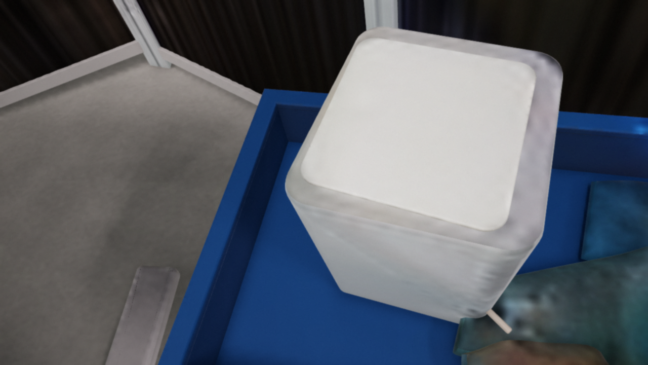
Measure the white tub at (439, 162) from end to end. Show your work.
Physical size: about 18.6 cm
Endpoints: (397, 307), (442, 36)
Size in the image = sqrt((442 - 397)^2 + (307 - 36)^2) = 275 px
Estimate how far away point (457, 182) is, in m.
0.24
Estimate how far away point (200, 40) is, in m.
0.94
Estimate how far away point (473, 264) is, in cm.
24.8
